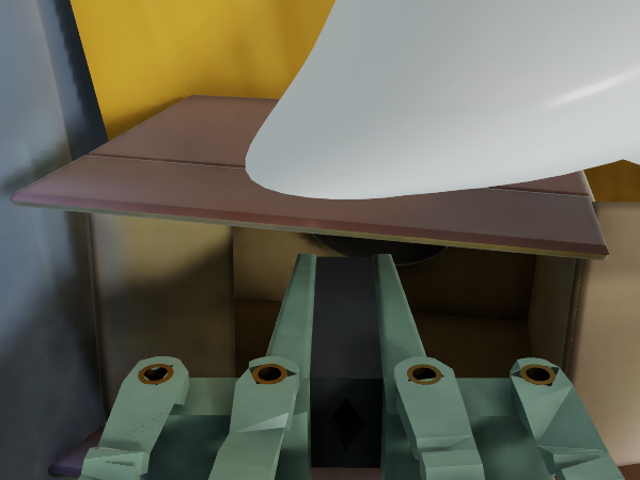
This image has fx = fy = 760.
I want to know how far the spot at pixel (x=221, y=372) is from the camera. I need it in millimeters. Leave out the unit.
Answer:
238
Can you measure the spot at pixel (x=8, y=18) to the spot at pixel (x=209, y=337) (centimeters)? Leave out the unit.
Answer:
10.8
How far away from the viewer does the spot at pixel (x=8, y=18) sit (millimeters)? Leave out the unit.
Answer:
217
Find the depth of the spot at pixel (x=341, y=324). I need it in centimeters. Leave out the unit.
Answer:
15.6
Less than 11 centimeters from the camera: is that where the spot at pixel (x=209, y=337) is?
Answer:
nope
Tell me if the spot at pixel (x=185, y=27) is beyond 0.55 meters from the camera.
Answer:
nope
